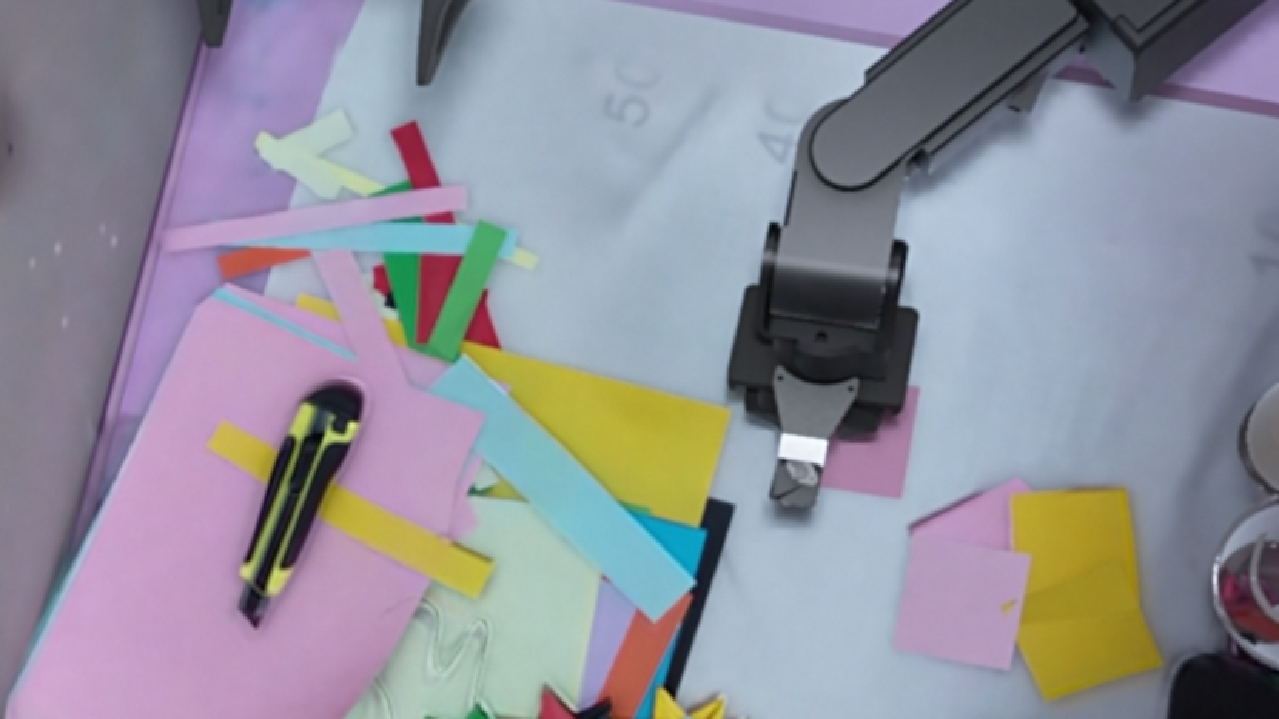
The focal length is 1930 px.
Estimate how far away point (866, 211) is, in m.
1.001
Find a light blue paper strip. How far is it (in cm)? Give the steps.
Position in the image: (590, 513)
Opposite edges: (443, 375), (676, 601)
Apparent span = sqrt((676 - 443)^2 + (601 - 375)^2) = 325 px
Actual span ≈ 21.1 cm
Depth = focal length * actual span / apparent span = 1930 * 21.1 / 325 = 125.3 cm
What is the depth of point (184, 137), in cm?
131.5
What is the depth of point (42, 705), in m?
1.256
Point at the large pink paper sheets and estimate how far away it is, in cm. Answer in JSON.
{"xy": [173, 611], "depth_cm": 126.5}
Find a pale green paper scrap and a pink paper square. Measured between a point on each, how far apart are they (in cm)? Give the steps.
Pale green paper scrap: at (299, 145), depth ≈ 128.5 cm
Pink paper square: at (937, 602), depth ≈ 119.3 cm
Difference in the image plane ≈ 50.6 cm
Depth difference = 128.5 - 119.3 = 9.2 cm
Straight-line distance = sqrt(difference in the image plane^2 + depth difference^2) = sqrt(50.6^2 + 9.2^2) = 51.4 cm
